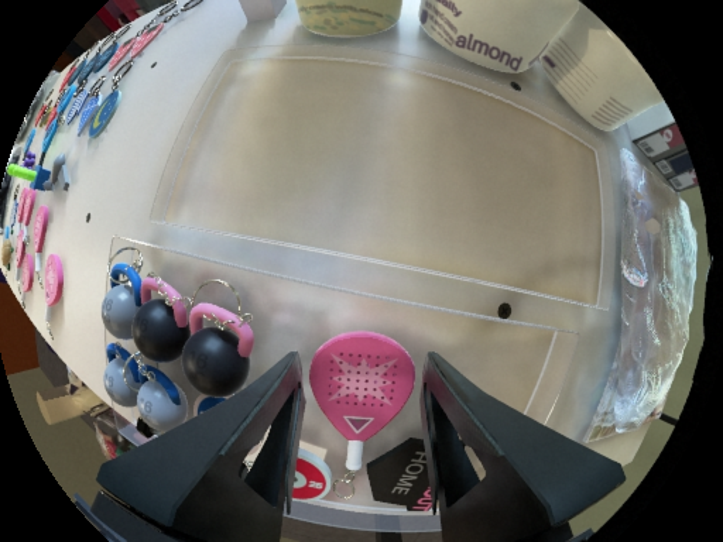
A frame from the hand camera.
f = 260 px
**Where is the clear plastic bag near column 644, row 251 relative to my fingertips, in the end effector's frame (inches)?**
It's 7.7 in to the right, 1.8 in up and 0.9 in forward in the gripper's frame.

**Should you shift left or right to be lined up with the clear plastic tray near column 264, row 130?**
Left, I think.

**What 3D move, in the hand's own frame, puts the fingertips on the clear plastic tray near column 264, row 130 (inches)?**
The TCP reaches the clear plastic tray near column 264, row 130 after a tool-frame translation of 1.9 in to the left, 3.7 in up and 2.2 in forward.

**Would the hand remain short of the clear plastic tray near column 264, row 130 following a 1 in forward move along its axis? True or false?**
True.

